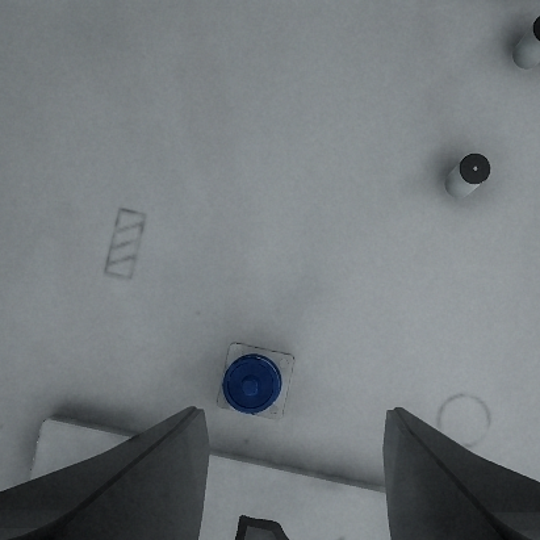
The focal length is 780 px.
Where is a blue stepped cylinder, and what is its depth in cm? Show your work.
Location: (255, 379)
Edges: (231, 364), (271, 403)
Size in pixels = sqrt((271 - 231)**2 + (403 - 364)**2) = 56 px
Physical size ~ 1.3 cm
Depth = focal length * physical size / size in pixels = 780 * 1.3 / 56 = 18.1 cm
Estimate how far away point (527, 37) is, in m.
0.198
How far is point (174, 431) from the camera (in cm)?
10.7
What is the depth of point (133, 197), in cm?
20.8
